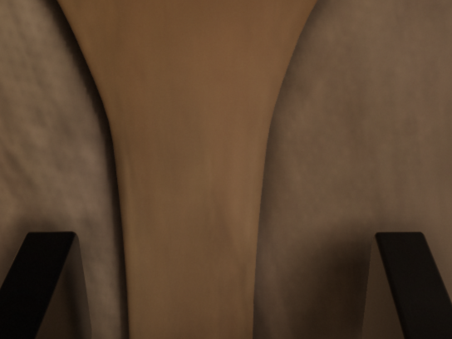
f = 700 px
The forward distance from the fingertips along the gripper's pointing direction to the spot at <28, 134> is 8 mm.
The lateral correction needed for the spot at <28, 134> is to the left.
In the wrist camera image, pointing straight at the spot at <28, 134> requires the gripper to move up.
